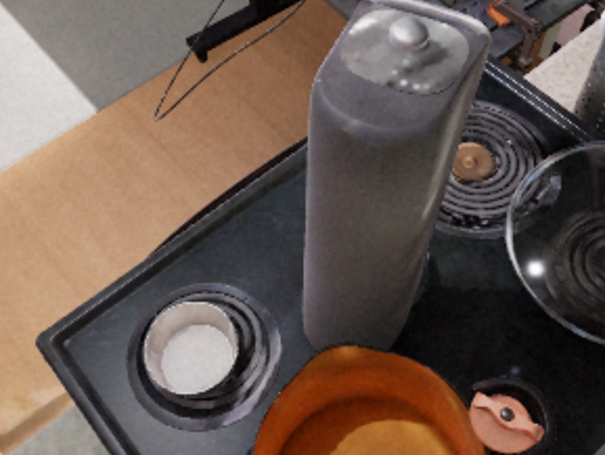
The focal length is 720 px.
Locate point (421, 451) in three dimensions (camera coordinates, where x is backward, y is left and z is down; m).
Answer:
(-0.791, -0.129, 0.243)

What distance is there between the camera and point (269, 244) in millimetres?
954

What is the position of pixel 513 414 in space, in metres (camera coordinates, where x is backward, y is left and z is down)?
(-0.657, -0.190, 0.168)

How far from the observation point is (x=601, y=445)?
80.5cm

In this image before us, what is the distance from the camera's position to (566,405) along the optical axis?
0.831 metres

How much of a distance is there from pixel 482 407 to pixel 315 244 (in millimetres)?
215

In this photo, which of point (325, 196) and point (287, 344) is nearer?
point (325, 196)

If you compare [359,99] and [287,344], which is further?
[287,344]

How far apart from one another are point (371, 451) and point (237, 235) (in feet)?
1.081

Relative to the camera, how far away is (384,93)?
54.4 centimetres

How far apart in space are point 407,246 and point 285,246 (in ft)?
1.031

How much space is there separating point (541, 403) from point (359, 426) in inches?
8.56

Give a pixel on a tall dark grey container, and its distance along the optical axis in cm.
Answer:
(371,116), 53.4 cm

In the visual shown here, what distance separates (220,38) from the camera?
2.273m

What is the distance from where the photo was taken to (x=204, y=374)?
2.791 feet

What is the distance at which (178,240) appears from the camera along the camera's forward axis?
0.948m

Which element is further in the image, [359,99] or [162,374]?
[162,374]

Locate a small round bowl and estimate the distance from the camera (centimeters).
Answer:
[181, 353], 86.5 centimeters

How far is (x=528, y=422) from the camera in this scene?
65.2 centimetres
